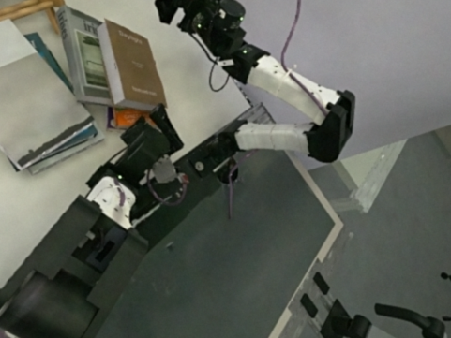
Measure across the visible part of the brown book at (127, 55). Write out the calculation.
Real span ≈ 21.6 cm
Edge pixels: (120, 25), (141, 110)
Span in the image = √((141 - 120)² + (110 - 25)²) = 88 px
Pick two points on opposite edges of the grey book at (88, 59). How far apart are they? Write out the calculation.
Real span ≈ 22.3 cm
Edge pixels: (77, 10), (100, 105)
Span in the image = √((100 - 77)² + (105 - 10)²) = 98 px
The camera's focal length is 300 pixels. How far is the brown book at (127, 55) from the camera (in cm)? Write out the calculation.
Depth = focal length · real span / span in the image = 300 · 21.6 / 88 = 73.6 cm
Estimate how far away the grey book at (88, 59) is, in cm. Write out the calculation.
Depth = focal length · real span / span in the image = 300 · 22.3 / 98 = 68.3 cm
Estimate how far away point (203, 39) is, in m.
0.66
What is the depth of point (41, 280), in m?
0.26
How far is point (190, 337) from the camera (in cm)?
69.3
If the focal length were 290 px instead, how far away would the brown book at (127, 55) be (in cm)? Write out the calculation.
Depth = focal length · real span / span in the image = 290 · 21.6 / 88 = 71.2 cm
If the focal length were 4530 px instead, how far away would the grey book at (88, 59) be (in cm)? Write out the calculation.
Depth = focal length · real span / span in the image = 4530 · 22.3 / 98 = 1030.8 cm
